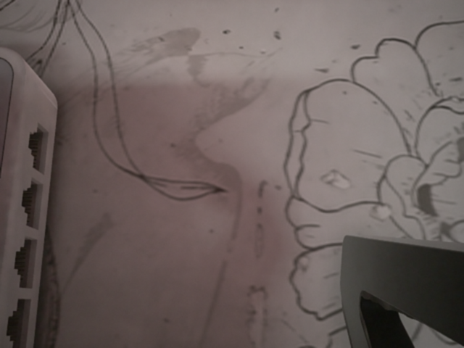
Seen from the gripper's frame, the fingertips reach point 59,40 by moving 1.3 in left, 1.7 in up and 2.3 in forward.
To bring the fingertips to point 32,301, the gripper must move 1.2 in left, 0.7 in down and 0.5 in forward.
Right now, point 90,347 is 1.4 in from the gripper tips.
